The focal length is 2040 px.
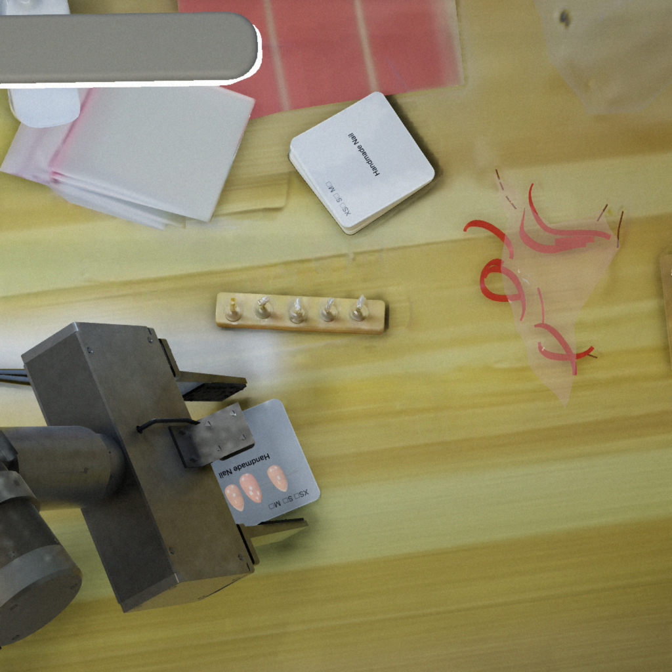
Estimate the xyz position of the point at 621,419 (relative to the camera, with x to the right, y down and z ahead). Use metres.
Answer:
(0.190, 0.056, 1.356)

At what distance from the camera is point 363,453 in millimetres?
1345

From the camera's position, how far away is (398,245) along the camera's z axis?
138.6cm

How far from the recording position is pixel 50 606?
40.12 inches

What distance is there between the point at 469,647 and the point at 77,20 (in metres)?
0.49

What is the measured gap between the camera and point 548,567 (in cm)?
132.7

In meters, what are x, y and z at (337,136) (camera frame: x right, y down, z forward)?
(0.001, -0.136, 1.392)

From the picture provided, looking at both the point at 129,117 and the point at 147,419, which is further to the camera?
the point at 129,117

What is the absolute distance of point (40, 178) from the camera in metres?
1.39

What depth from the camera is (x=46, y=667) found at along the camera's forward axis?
4.266 ft

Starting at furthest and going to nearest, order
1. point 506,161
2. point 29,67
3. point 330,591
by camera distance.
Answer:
point 506,161, point 330,591, point 29,67

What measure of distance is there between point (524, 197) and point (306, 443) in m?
0.23

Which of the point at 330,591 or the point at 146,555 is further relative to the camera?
the point at 330,591

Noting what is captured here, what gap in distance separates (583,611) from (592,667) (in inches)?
1.43

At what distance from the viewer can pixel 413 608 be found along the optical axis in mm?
1317

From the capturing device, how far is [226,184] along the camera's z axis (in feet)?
4.58

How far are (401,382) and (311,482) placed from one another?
91 millimetres
